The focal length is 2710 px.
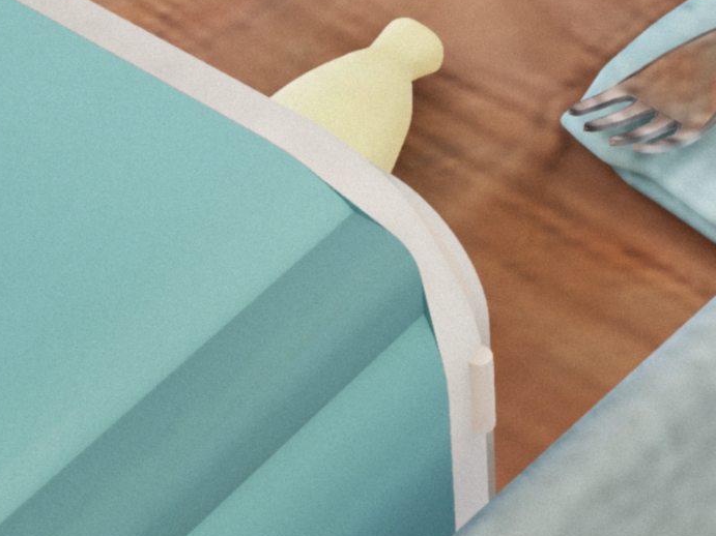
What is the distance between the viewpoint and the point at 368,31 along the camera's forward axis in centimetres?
67.0

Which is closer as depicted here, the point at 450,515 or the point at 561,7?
the point at 450,515

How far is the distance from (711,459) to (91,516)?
0.103 m

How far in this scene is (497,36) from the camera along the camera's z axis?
666mm

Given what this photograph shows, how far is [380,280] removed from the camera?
41.1 centimetres

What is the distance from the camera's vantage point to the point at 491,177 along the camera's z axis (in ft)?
2.067

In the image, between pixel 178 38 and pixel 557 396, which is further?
pixel 178 38

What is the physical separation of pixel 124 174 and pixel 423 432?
0.204 ft

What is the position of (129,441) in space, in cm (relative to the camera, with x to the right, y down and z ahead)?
(-3.3, 2.5, 38.6)

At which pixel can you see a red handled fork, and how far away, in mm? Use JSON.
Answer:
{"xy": [690, 85], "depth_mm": 615}

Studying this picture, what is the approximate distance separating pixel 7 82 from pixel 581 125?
21.6 cm

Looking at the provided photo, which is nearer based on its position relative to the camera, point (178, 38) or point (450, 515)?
point (450, 515)

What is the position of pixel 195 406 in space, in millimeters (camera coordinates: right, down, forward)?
(-23, 20, 391)

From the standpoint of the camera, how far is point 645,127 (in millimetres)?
606

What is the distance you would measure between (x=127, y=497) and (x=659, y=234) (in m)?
0.258

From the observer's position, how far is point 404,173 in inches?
24.89

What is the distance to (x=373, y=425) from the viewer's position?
0.417 meters

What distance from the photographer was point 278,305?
0.404 metres
